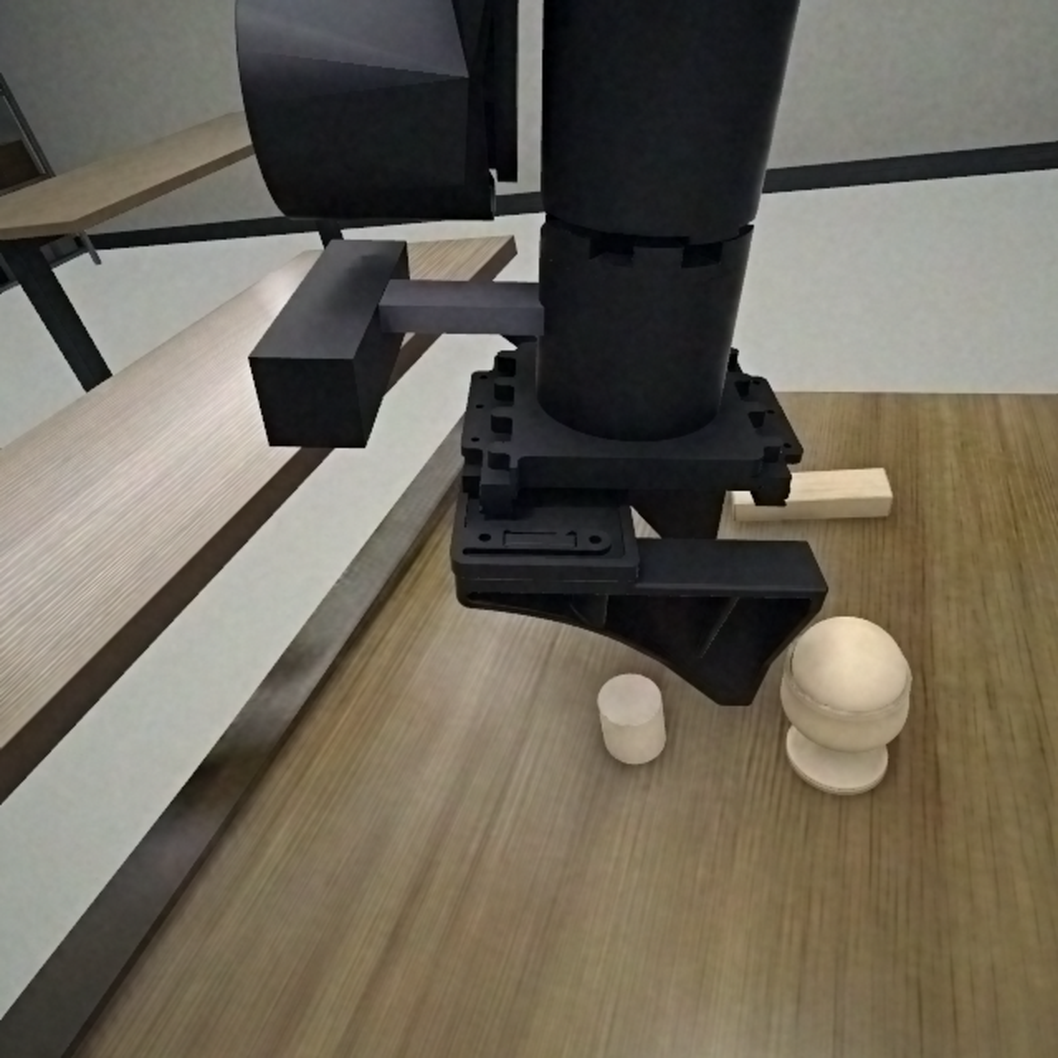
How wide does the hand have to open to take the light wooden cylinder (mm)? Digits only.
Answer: 28
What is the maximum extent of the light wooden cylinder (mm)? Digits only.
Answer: 40
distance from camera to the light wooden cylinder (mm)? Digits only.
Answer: 327
